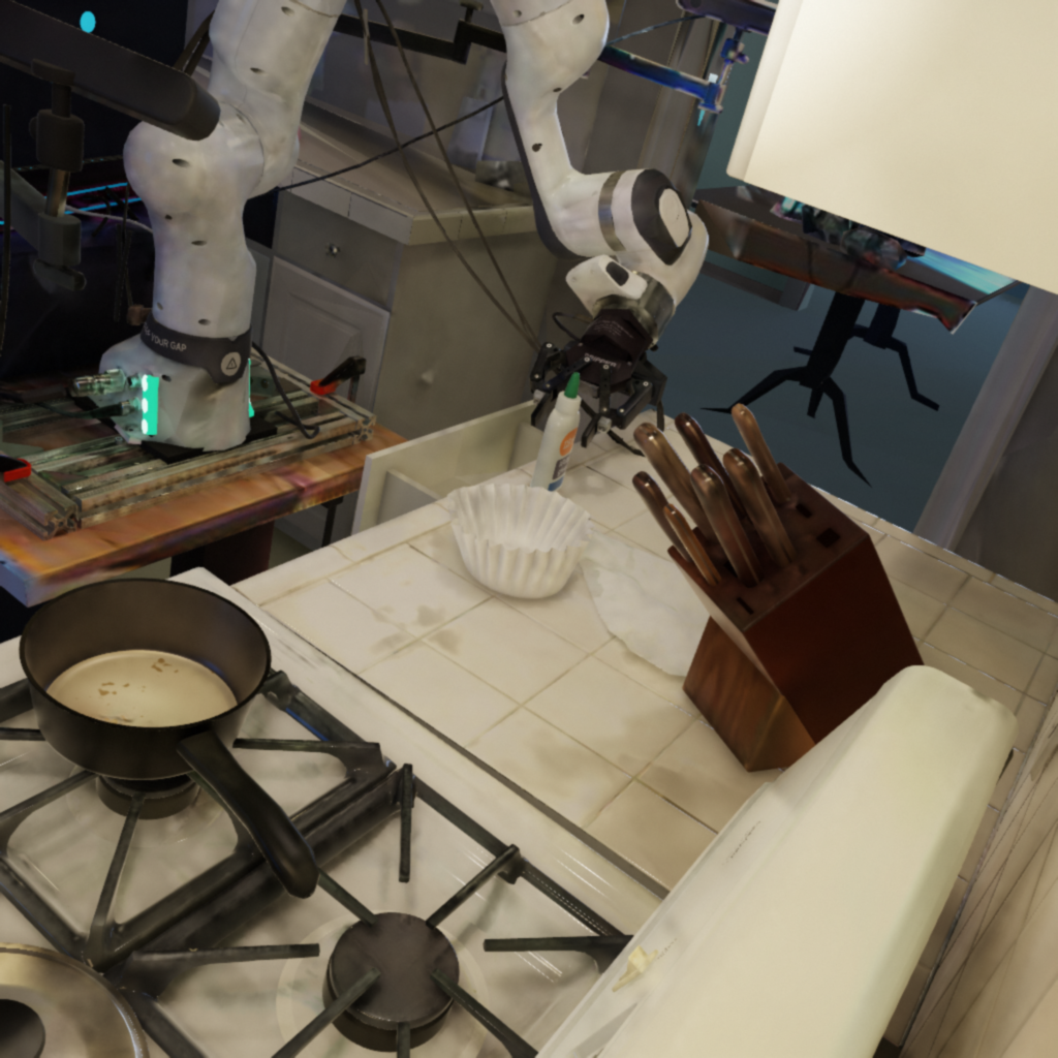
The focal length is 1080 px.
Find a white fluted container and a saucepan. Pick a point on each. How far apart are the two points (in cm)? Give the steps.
White fluted container: pixel (497, 537), depth: about 110.5 cm
Saucepan: pixel (196, 665), depth: about 79.5 cm
Difference in the image plane: about 23.2 cm
Depth difference = 110.5 - 79.5 = 31.0 cm
Distance = sqrt(difference in the image plane^2 + depth difference^2) = sqrt(23.2^2 + 31.0^2) = 38.7 cm
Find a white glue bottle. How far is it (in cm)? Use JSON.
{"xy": [550, 470], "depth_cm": 119.8}
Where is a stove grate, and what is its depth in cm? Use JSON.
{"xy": [359, 821], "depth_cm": 74.3}
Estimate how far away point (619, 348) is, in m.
1.241
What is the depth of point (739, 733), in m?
0.885
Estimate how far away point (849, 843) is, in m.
0.441
